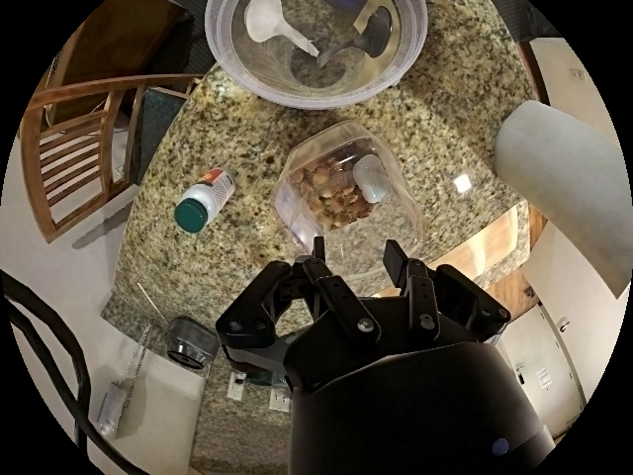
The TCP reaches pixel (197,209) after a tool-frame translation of 158 mm to the left, 21 mm up and 48 mm forward.
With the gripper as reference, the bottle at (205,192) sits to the left.
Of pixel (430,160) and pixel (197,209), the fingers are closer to pixel (197,209).
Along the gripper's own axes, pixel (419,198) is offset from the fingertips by 131 mm to the right, 10 mm up and 158 mm forward.
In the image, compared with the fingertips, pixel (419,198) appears higher.
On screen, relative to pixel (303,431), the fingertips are higher.
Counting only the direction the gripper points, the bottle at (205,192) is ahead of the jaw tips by 72 mm.
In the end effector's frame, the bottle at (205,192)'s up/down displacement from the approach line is 35 mm up.
